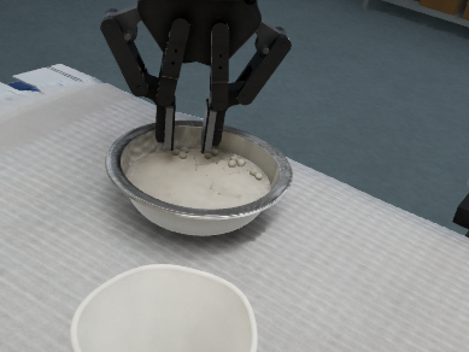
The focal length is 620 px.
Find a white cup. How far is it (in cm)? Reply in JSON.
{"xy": [157, 321], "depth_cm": 29.6}
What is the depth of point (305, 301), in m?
0.41
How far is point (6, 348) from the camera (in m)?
0.33
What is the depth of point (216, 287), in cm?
28.5
